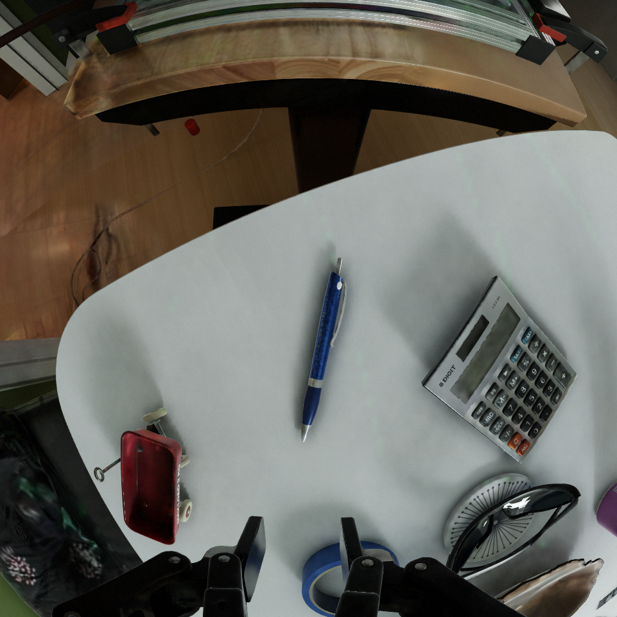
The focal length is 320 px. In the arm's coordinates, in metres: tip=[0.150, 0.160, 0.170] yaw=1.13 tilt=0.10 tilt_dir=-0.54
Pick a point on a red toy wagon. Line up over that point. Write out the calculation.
Red toy wagon: pixel (158, 485)
Going straight down, the gripper lands at: (308, 454)
Gap right in the image ≈ -0.121 m
Gap up in the image ≈ -0.029 m
Image right, in the arm's axes = (cos(yaw), sin(yaw)) = (cos(1.13), sin(1.13)) = (0.427, 0.904)
Image up, in the arm's axes = (-sin(yaw), cos(yaw)) = (-0.904, 0.427)
Move = gap right · image right + gap up · image up = -0.121 · (0.427, 0.904) + (-0.029) · (-0.904, 0.427) = (-0.025, -0.122) m
Target = tip + move = (0.150, 0.160) + (-0.025, -0.122) = (0.125, 0.038) m
Distance to move = √((-0.025)² + (-0.122)²) = 0.125 m
Already lined up (within 0.02 m)? 0.125 ≥ 0.02, so no
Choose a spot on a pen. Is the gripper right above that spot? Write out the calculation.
Pen: pixel (334, 280)
Going straight down, the gripper lands at: (308, 454)
Gap right in the image ≈ 0.020 m
Gap up in the image ≈ 0.134 m
Image right, in the arm's axes = (cos(yaw), sin(yaw)) = (cos(1.13), sin(1.13)) = (0.427, 0.904)
Image up, in the arm's axes = (-sin(yaw), cos(yaw)) = (-0.904, 0.427)
Move = gap right · image right + gap up · image up = 0.020 · (0.427, 0.904) + 0.134 · (-0.904, 0.427) = (-0.113, 0.075) m
Target = tip + move = (0.150, 0.160) + (-0.113, 0.075) = (0.037, 0.235) m
Distance to move = √((-0.113)² + 0.075²) = 0.136 m
Lined up (within 0.02 m)? 0.136 ≥ 0.02, so no
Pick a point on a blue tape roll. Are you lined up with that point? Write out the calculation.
Blue tape roll: pixel (309, 575)
Going straight down, the gripper lands at: (308, 454)
Gap right in the image ≈ 0.001 m
Gap up in the image ≈ -0.114 m
Image right, in the arm's axes = (cos(yaw), sin(yaw)) = (cos(1.13), sin(1.13)) = (0.427, 0.904)
Image up, in the arm's axes = (-sin(yaw), cos(yaw)) = (-0.904, 0.427)
Move = gap right · image right + gap up · image up = 0.001 · (0.427, 0.904) + (-0.114) · (-0.904, 0.427) = (0.103, -0.048) m
Target = tip + move = (0.150, 0.160) + (0.103, -0.048) = (0.253, 0.112) m
Distance to move = √(0.103² + (-0.048)²) = 0.114 m
Lined up (within 0.02 m)? 0.114 ≥ 0.02, so no
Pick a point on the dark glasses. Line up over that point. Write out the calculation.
Dark glasses: pixel (518, 503)
Going straight down, the gripper lands at: (308, 454)
Gap right in the image ≈ 0.195 m
Gap up in the image ≈ -0.068 m
Image right, in the arm's axes = (cos(yaw), sin(yaw)) = (cos(1.13), sin(1.13)) = (0.427, 0.904)
Image up, in the arm's axes = (-sin(yaw), cos(yaw)) = (-0.904, 0.427)
Move = gap right · image right + gap up · image up = 0.195 · (0.427, 0.904) + (-0.068) · (-0.904, 0.427) = (0.145, 0.147) m
Target = tip + move = (0.150, 0.160) + (0.145, 0.147) = (0.295, 0.307) m
Distance to move = √(0.145² + 0.147²) = 0.206 m
Already lined up (within 0.02 m)? 0.206 ≥ 0.02, so no
